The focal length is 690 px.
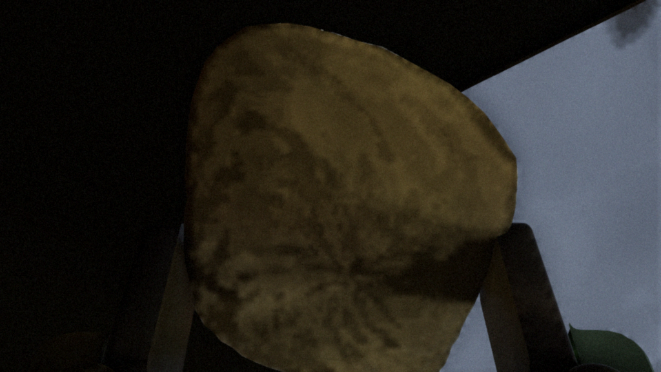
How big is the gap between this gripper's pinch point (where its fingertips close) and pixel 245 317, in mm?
27

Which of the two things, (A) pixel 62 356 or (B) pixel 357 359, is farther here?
(B) pixel 357 359

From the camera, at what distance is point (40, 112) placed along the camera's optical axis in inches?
5.91

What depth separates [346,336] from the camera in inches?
6.14

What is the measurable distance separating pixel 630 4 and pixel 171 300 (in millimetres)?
102

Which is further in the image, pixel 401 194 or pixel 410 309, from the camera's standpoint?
pixel 410 309

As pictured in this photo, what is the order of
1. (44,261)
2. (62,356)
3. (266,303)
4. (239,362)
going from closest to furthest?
(62,356) → (266,303) → (44,261) → (239,362)

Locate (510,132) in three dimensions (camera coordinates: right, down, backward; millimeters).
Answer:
(39, -12, -150)

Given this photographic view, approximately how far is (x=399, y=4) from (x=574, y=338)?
0.068 metres

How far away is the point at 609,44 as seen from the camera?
0.133 meters

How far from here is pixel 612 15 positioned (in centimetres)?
12.9

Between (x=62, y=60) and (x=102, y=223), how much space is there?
0.162 ft

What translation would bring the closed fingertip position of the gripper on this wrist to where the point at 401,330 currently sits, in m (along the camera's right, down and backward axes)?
(0.014, 0.021, -0.004)

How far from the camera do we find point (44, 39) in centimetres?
13.7

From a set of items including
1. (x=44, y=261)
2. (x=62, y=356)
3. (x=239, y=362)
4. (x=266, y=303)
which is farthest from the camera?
(x=239, y=362)

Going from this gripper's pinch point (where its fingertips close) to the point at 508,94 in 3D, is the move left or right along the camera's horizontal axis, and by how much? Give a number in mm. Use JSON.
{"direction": "right", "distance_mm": 35}

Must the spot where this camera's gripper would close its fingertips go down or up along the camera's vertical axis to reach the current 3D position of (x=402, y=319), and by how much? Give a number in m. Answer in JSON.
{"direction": "down", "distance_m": 0.018}

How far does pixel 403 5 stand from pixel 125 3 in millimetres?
53

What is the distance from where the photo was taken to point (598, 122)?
147 millimetres

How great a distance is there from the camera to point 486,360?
8.44 inches

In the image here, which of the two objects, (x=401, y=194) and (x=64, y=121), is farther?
(x=64, y=121)

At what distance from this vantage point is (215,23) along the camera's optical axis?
5.29 inches

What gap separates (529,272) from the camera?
0.125 meters

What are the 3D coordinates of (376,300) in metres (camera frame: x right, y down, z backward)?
(0.010, 0.024, -0.146)

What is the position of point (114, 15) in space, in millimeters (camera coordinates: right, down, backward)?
(-42, -33, -133)

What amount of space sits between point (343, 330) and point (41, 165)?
0.080 meters
